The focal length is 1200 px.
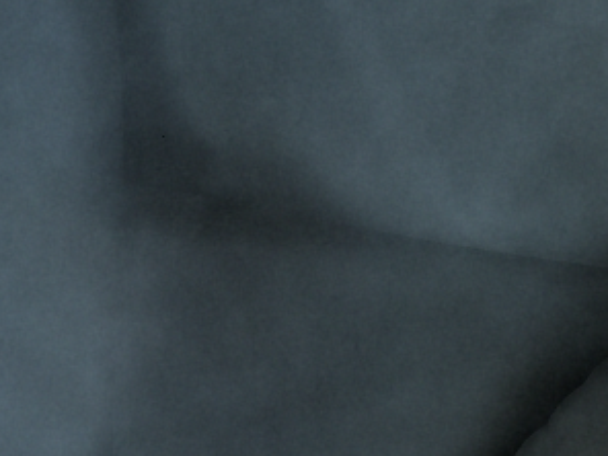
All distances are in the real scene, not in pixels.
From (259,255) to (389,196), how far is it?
0.010 m

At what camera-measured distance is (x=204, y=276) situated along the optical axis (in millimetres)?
88

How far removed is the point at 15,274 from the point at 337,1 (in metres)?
0.031

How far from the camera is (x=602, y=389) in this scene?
0.235 feet

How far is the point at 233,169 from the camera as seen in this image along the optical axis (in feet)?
0.294

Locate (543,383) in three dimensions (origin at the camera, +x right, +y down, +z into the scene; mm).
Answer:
(16, 10, 78)

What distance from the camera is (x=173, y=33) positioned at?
8.9 centimetres

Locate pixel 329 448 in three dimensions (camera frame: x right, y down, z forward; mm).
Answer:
(2, 15, 84)

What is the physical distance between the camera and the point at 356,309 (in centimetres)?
8.3

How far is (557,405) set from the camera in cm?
7.7

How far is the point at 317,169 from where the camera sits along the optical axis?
85 mm

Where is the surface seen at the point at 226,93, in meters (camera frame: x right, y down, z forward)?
(-0.005, -0.010, 0.088)

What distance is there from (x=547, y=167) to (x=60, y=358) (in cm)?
3.9

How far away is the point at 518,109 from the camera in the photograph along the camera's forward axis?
0.076 metres

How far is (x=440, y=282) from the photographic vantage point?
8.1 centimetres

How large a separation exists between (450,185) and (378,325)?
1.1 cm
